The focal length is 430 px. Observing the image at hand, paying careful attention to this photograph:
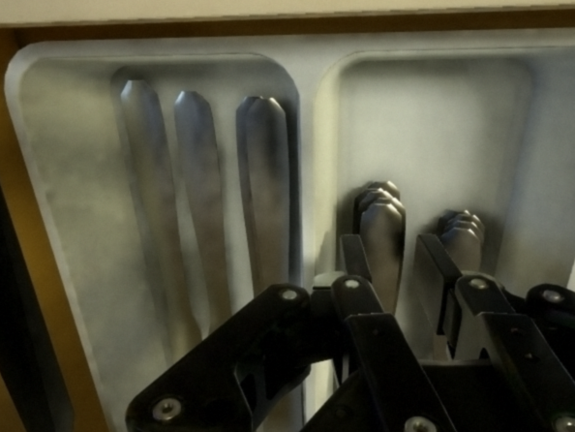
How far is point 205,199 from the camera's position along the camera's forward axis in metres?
0.20

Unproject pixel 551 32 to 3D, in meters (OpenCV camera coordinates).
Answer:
(0.071, -0.050, 0.115)

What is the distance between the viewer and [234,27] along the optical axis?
0.17 metres

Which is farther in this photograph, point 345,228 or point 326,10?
point 345,228

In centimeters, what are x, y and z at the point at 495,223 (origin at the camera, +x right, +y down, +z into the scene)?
(9.3, 0.3, 19.0)

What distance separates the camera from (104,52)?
134mm

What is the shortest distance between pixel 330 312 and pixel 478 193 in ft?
0.34

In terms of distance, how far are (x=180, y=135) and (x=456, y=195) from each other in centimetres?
12.4

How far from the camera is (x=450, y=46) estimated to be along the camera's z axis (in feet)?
0.39

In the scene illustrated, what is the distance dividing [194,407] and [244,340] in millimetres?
22

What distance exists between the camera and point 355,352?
0.309 ft

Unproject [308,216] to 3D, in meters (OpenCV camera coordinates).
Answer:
(0.007, 0.000, 0.147)

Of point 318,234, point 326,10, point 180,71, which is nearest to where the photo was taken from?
point 326,10

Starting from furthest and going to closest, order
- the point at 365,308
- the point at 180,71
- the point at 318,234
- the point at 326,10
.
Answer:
the point at 180,71, the point at 318,234, the point at 365,308, the point at 326,10

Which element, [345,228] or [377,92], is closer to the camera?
[377,92]

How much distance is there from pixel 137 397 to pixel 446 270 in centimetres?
9.8

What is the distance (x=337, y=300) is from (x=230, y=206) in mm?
100

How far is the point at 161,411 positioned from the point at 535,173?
0.514 feet

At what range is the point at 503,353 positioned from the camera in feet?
0.29

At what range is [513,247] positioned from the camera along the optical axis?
18.3 cm

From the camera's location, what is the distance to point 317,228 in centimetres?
15.5

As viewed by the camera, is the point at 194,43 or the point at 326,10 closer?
the point at 326,10

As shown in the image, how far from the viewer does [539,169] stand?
162mm
